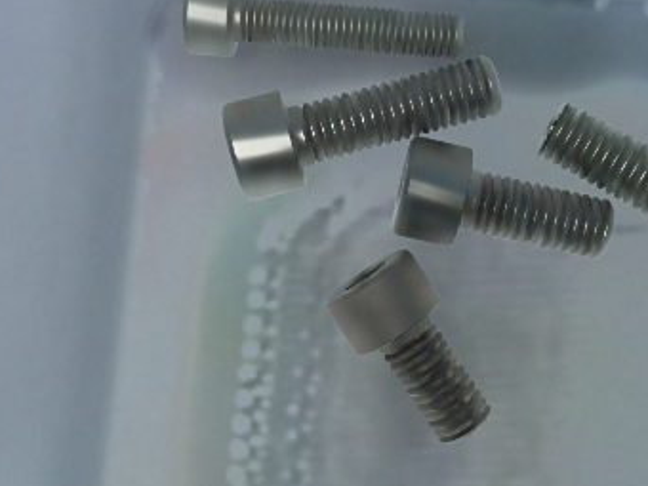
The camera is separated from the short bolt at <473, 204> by 0.113 m.
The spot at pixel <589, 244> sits 0.114 m from the camera.
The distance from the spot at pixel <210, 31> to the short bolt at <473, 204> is 0.040 m.
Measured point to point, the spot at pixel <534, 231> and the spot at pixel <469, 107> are 0.018 m apart.
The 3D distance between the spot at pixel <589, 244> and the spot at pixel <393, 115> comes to 0.029 m.
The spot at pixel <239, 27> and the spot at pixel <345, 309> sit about 0.039 m from each other.
